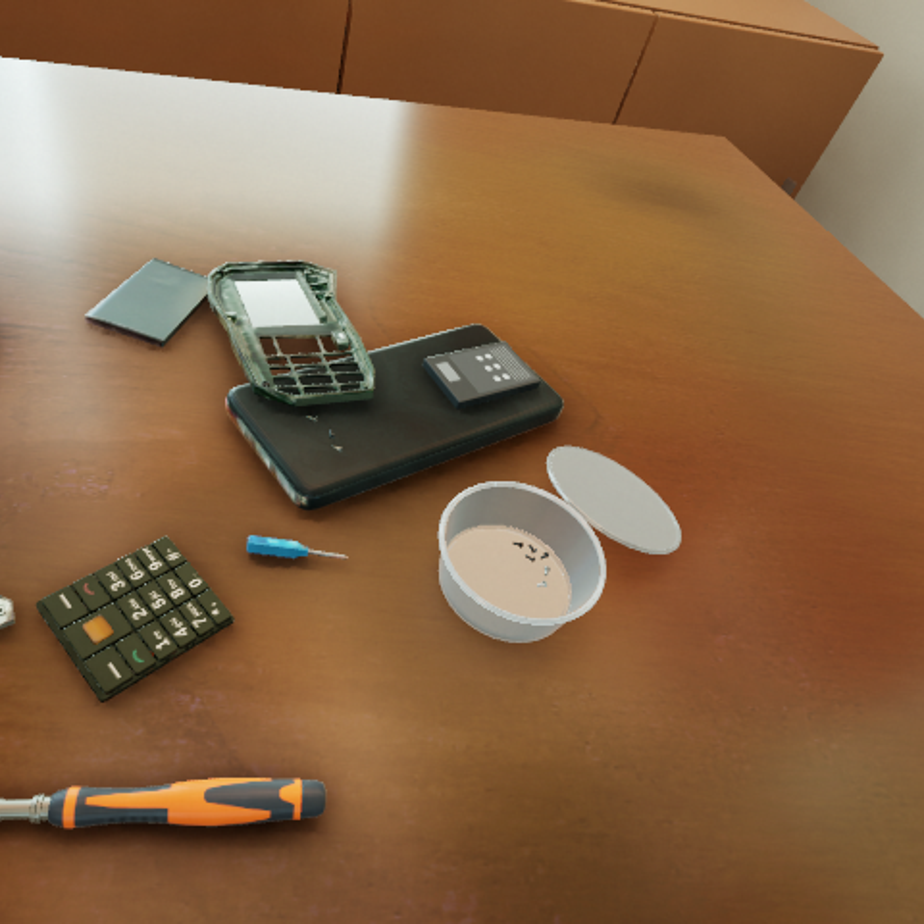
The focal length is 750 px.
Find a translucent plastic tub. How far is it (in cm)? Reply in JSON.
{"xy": [486, 593], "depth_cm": 31.4}
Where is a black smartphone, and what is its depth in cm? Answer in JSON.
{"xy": [372, 459], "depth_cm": 33.8}
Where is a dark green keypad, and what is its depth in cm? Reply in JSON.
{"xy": [156, 584], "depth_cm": 28.6}
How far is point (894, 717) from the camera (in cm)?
32.1
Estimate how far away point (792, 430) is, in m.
0.447
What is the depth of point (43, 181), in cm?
45.5
